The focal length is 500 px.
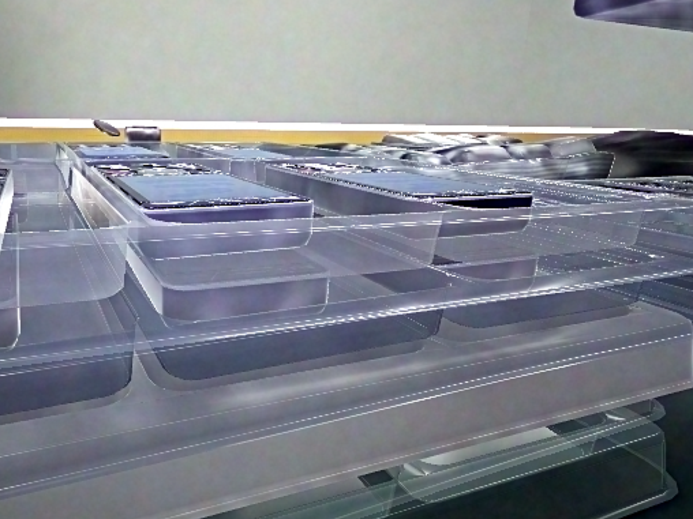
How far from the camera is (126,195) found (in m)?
0.13

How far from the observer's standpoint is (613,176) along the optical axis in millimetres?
968

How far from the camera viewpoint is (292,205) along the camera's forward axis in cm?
13.7

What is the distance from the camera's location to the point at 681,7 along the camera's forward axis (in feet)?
0.72

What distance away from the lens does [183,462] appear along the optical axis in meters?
0.10

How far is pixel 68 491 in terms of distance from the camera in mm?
85

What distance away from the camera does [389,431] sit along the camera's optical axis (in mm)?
130

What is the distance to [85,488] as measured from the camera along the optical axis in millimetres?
87

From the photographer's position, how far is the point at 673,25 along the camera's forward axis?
25.0cm

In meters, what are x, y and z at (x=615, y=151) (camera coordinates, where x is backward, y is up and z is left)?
(-0.967, 0.186, -0.396)
